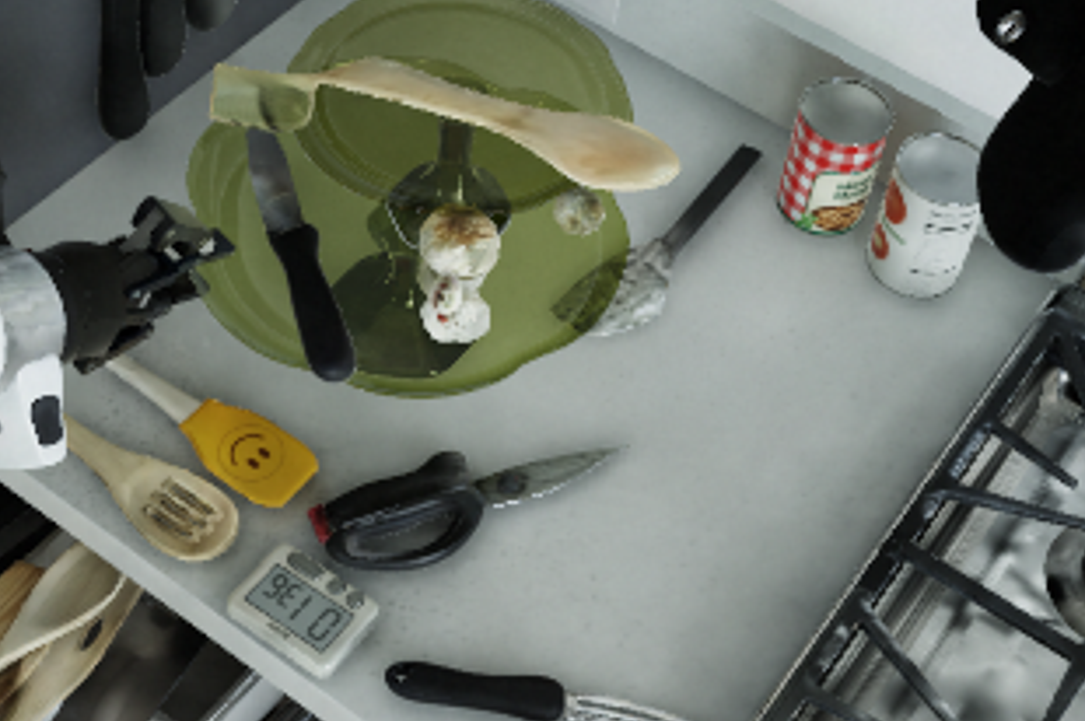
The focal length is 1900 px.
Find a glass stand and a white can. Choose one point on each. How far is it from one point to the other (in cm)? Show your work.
Glass stand: pixel (456, 29), depth ≈ 130.1 cm
White can: pixel (908, 250), depth ≈ 144.6 cm
Gap across the image ≈ 36.8 cm
Depth gap = 144.6 − 130.1 = 14.5 cm
Total distance = √(gap across the image² + depth gap²) = √(36.8² + 14.5²) = 39.6 cm
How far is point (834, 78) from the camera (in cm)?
148.0
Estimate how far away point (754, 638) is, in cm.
126.5
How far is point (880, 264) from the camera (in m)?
1.478
